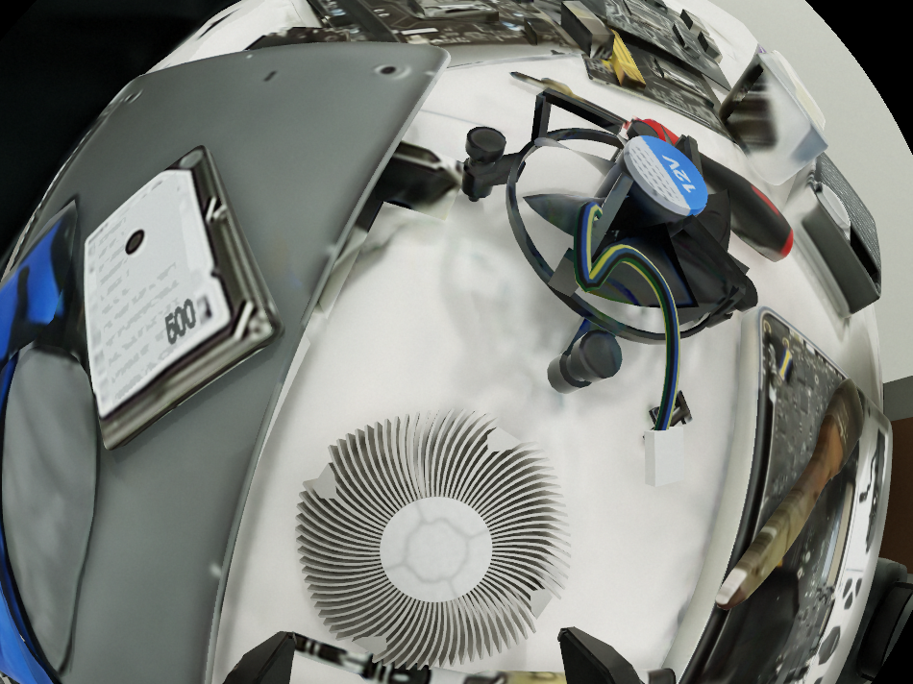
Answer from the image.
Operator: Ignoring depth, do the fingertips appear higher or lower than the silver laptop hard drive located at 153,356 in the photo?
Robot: lower
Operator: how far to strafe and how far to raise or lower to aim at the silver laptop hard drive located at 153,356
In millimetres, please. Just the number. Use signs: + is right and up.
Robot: [-79, 86]
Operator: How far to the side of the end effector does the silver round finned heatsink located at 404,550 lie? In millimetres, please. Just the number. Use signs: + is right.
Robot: -8
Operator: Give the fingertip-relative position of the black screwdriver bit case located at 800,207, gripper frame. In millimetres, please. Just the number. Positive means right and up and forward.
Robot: [255, 186, 83]
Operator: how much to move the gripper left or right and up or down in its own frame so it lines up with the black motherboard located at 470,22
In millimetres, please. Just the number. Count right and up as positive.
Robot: [33, 316]
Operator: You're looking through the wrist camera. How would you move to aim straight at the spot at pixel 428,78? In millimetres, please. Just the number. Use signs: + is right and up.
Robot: [0, 193]
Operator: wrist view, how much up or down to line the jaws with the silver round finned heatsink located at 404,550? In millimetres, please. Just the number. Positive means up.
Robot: 28
